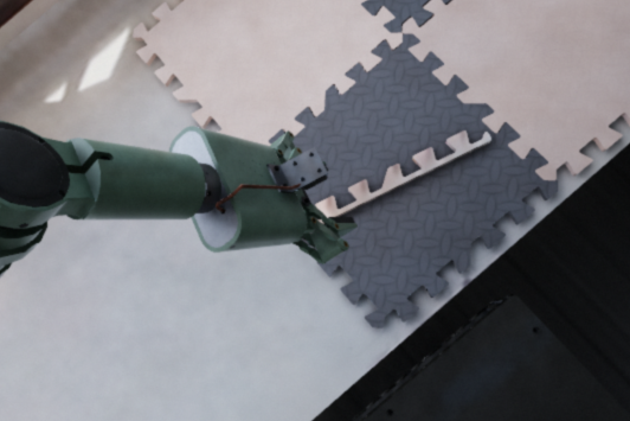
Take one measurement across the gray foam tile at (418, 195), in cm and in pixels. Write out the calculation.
Real span ≈ 29.5 cm
Edges: (326, 89), (471, 257)
Span in the image = √((471 - 326)² + (257 - 89)²) = 222 px
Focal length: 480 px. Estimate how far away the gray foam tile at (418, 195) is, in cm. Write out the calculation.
Depth = focal length × real span / span in the image = 480 × 29.5 / 222 = 63.8 cm
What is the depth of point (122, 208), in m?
0.28
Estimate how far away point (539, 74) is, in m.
0.62
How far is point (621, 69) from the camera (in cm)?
60.2
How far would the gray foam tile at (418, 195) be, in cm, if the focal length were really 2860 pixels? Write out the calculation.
Depth = focal length × real span / span in the image = 2860 × 29.5 / 222 = 380.0 cm
